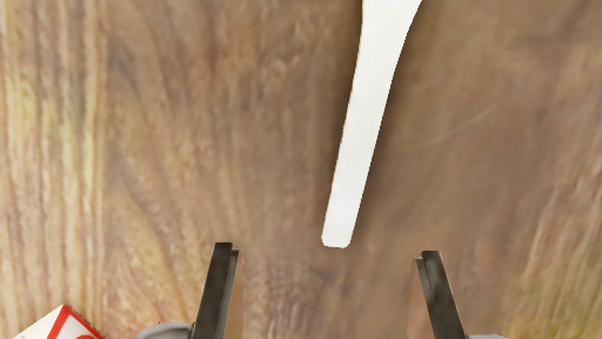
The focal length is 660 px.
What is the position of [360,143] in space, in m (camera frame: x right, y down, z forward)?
(0.019, -0.008, 0.210)

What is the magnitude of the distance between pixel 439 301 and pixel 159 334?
0.171ft

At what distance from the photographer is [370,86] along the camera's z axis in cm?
20.0

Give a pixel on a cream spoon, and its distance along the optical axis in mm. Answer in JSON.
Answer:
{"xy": [359, 137], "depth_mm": 209}

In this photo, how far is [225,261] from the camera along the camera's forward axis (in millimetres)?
137

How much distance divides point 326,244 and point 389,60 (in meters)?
0.070

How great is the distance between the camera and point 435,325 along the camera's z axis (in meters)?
0.119

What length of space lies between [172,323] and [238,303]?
0.070 ft

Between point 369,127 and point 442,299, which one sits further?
point 369,127

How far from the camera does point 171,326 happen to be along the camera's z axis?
119 mm

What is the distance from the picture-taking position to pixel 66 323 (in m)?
0.240

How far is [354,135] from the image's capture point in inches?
8.23

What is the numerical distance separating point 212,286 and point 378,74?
95 mm

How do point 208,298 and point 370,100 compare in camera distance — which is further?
point 370,100

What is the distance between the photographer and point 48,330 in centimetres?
23.2

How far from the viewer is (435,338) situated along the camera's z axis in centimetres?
11.6

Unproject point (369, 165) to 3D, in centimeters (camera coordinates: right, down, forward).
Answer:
(2.2, -0.1, 21.5)

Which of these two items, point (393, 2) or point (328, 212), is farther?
point (328, 212)
